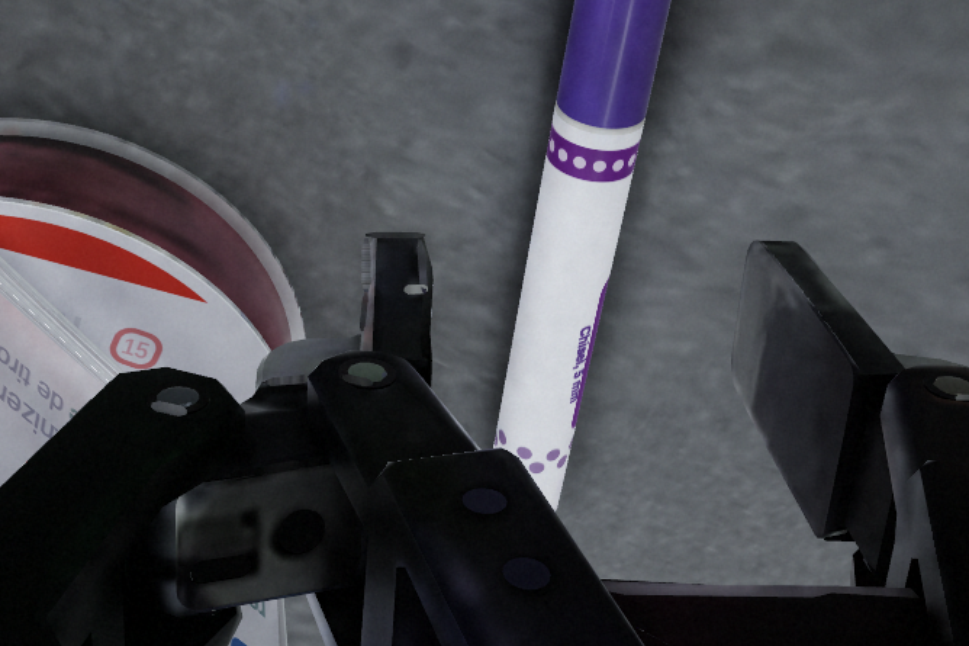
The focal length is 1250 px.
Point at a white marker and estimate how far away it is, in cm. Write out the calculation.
Location: (580, 205)
Edge pixels: (520, 298), (600, 314)
Size in pixels = sqrt((600 - 520)^2 + (314 - 298)^2) = 82 px
Actual size ≈ 1.4 cm
Distance from the camera = focal length * actual size / size in pixels = 1250 * 1.4 / 82 = 21.3 cm
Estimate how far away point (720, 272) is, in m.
0.226
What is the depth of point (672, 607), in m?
0.099
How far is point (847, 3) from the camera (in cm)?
19.8
